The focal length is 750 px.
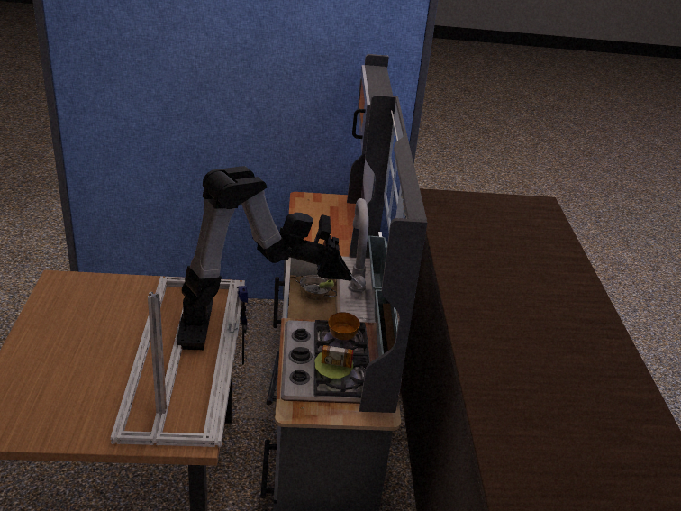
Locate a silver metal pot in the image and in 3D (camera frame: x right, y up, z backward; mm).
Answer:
(311, 281), at (-90, -81, -2340)

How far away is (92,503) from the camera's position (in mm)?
2131

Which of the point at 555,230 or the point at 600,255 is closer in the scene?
the point at 555,230

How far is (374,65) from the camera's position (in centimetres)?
233.3

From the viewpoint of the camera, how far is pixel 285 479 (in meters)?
1.891

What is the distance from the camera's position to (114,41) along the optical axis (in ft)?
7.777

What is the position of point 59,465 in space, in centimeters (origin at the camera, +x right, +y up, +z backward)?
(-82.3, -61.4, -223.3)

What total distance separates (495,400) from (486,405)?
1.07 inches

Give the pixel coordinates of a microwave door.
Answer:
(361, 111)

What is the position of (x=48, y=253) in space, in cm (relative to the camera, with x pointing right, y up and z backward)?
(-119.5, 0.7, -312.6)

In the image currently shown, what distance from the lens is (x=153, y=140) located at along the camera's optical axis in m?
2.554

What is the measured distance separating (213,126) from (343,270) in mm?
787

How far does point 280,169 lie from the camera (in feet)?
8.613

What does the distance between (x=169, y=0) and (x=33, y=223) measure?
1.438 m

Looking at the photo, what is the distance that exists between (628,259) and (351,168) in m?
1.633

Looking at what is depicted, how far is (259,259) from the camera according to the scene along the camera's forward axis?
111.31 inches

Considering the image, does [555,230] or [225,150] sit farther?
[225,150]

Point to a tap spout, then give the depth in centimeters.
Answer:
(362, 214), 206.4 centimeters

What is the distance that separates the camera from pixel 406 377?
2.495m

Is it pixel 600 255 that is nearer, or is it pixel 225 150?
pixel 225 150
